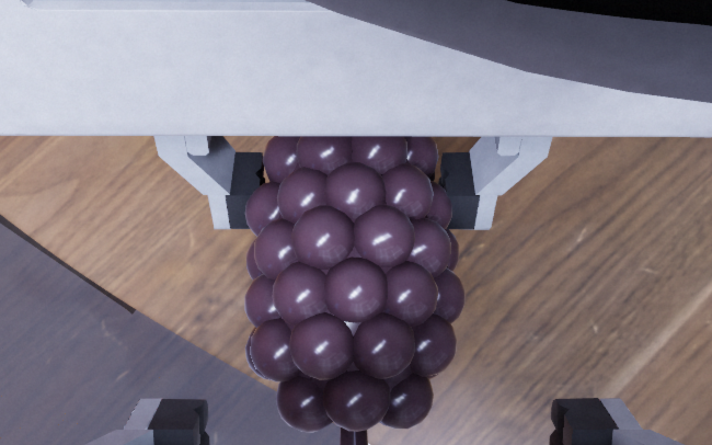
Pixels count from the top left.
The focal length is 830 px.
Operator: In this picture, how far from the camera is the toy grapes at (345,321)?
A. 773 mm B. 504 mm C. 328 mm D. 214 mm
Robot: D.
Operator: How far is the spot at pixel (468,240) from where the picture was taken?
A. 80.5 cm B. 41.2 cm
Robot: B.
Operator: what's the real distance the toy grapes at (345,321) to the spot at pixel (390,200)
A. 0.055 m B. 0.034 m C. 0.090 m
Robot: B.
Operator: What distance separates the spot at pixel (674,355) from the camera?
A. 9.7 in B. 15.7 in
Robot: B.
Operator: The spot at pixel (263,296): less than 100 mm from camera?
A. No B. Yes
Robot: A.
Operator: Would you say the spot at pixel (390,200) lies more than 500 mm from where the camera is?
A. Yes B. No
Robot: B.
